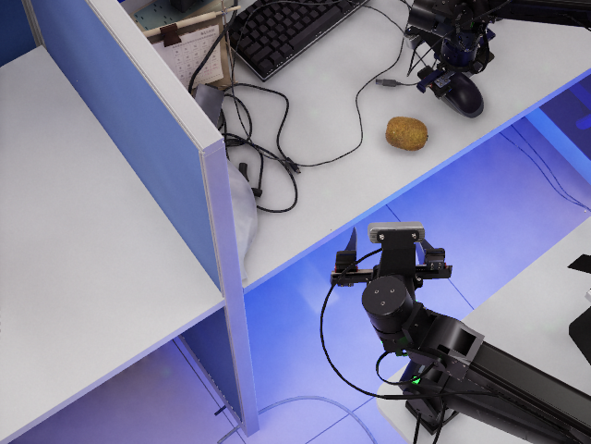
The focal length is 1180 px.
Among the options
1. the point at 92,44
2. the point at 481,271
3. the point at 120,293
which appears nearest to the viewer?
the point at 92,44

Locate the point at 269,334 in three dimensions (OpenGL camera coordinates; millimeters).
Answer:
(-59, -252, -2652)

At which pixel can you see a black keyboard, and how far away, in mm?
(281, 41), 2080 mm

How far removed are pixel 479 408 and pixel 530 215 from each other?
122.8cm

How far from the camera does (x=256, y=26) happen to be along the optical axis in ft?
6.859

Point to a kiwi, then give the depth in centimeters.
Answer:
[410,138], 197.2 centimeters

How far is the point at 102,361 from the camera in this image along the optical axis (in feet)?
6.031

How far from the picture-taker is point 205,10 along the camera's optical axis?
83.19 inches

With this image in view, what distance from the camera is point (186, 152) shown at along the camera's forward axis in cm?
156.2

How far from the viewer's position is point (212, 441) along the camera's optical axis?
99.90 inches

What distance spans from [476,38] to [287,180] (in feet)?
1.292

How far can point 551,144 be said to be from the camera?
288.3 centimetres

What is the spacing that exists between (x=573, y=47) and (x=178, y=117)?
91.4 cm

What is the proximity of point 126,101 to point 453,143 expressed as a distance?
1.954ft

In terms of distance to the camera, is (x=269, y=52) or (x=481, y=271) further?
(x=481, y=271)

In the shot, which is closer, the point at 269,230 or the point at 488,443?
the point at 488,443

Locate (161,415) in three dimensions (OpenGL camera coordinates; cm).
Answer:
(-29.2, -42.1, -256.4)

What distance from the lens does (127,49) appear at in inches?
60.92

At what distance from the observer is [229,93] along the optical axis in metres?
2.068
